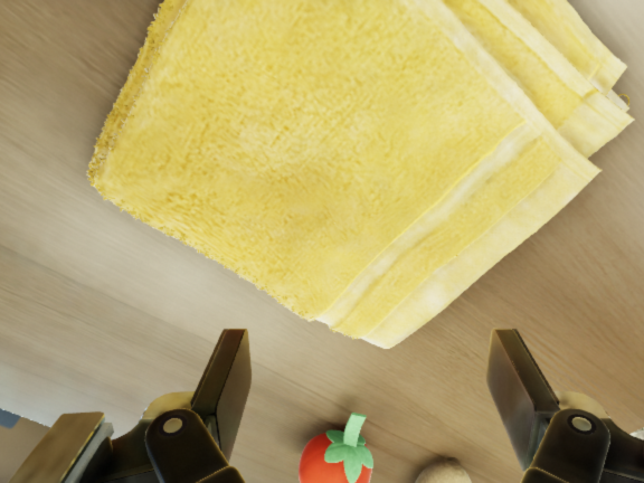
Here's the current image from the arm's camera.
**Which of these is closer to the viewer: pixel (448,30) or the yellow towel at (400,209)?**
pixel (448,30)

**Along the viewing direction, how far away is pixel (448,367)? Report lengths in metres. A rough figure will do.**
0.30

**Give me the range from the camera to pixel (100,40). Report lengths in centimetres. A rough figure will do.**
19

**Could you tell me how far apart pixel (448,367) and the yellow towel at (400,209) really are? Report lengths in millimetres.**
144

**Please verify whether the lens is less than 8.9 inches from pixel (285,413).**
no

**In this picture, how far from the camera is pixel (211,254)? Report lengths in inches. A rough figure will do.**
9

